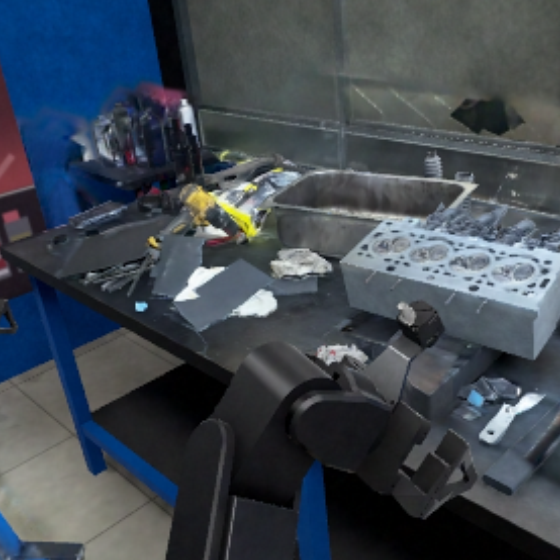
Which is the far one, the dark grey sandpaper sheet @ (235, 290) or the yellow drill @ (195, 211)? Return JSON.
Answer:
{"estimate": "yellow drill"}
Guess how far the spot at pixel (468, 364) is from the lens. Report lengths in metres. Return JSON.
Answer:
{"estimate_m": 1.13}
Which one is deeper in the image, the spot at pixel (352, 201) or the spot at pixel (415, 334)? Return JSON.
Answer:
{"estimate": "spot at pixel (352, 201)"}
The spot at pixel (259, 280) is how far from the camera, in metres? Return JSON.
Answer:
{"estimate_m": 1.56}
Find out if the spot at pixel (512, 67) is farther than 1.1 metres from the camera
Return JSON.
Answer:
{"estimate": true}
